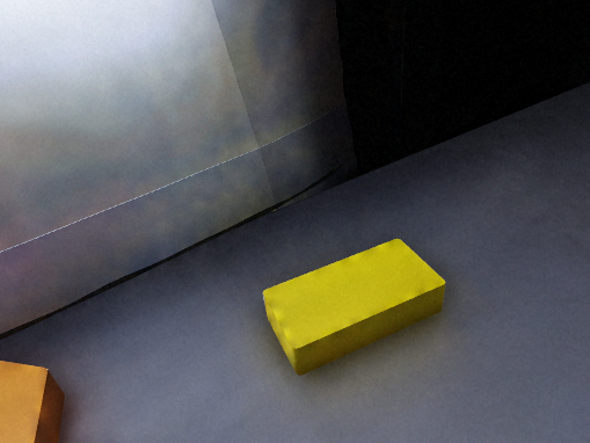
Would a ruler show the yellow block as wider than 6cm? nope
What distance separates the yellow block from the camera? 15.4cm
